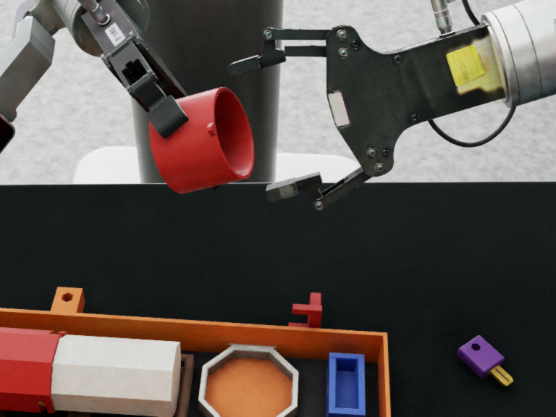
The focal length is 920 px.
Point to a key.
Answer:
[479, 363]

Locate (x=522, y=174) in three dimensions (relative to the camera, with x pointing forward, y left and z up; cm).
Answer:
(189.7, -50.6, 7.0)

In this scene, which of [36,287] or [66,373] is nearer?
[66,373]

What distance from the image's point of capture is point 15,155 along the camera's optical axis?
1878 millimetres

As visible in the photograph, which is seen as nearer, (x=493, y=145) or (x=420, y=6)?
(x=493, y=145)

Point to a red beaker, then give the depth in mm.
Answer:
(218, 127), 571 mm

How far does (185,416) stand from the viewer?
60.2 centimetres

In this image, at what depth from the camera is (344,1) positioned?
91.69 inches

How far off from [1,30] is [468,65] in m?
1.865

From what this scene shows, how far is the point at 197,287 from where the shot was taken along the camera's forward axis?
0.696 m

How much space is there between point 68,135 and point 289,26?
0.637m

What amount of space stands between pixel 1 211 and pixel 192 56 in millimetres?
263

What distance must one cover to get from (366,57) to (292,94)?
154.2cm

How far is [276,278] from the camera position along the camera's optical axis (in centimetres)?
70.6

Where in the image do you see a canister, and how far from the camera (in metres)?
(127,363), 0.579 metres

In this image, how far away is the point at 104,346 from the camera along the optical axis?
0.587 m

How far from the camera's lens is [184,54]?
0.905m

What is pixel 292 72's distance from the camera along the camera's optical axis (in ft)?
6.933

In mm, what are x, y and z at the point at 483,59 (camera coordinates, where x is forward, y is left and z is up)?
(520, -116, 84)

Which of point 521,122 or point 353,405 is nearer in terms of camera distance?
point 353,405
